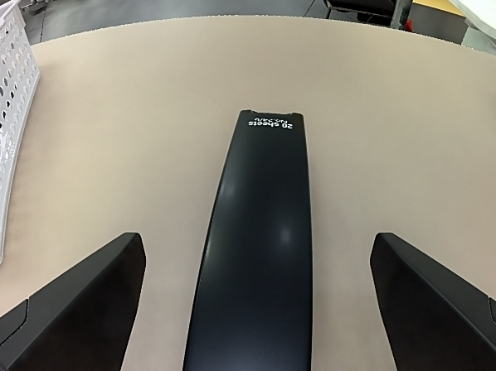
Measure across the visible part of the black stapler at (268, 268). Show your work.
Physical span ≈ 2.7 cm
Edge pixels: (200, 265), (312, 271)
Span in pixels = √((312 − 200)² + (271 − 265)²) = 112 px
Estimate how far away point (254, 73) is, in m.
0.20
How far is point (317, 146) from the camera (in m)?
0.16
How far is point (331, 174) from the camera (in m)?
0.15
